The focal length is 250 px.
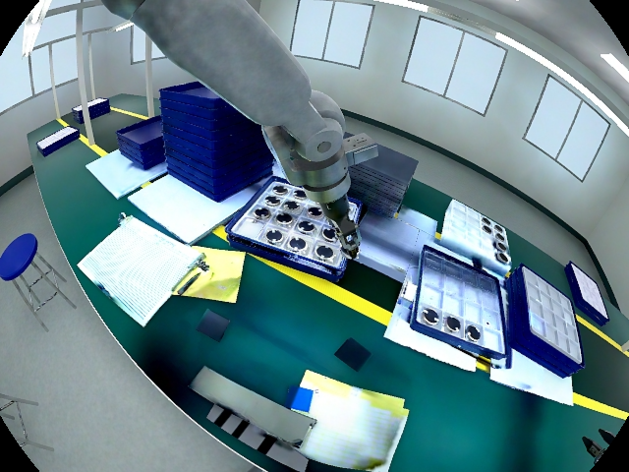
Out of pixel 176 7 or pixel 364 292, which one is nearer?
pixel 176 7

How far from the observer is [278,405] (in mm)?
343

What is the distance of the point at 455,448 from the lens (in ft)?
0.980

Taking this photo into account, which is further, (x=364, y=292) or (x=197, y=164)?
(x=197, y=164)

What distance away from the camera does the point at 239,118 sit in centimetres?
59.8

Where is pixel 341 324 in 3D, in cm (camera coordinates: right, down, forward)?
(5.6, 18.2, 49.1)

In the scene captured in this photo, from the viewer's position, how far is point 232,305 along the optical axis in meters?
0.478

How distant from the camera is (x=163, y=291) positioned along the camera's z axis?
45.8cm

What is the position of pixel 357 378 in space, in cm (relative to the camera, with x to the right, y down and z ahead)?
(7.9, 26.4, 40.8)

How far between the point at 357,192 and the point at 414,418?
652 millimetres

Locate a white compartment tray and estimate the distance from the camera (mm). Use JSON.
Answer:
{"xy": [490, 250], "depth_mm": 692}

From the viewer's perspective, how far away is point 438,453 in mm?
295

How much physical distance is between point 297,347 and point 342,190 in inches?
11.71

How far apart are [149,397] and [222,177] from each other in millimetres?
1046

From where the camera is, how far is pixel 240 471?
668 mm

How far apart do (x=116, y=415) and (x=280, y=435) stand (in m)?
1.064

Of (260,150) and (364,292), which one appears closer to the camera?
(364,292)

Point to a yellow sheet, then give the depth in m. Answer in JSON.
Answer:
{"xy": [228, 268], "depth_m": 0.541}

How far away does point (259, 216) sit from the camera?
61.0 centimetres

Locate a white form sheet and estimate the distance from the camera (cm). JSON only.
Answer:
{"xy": [142, 270], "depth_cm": 48.0}
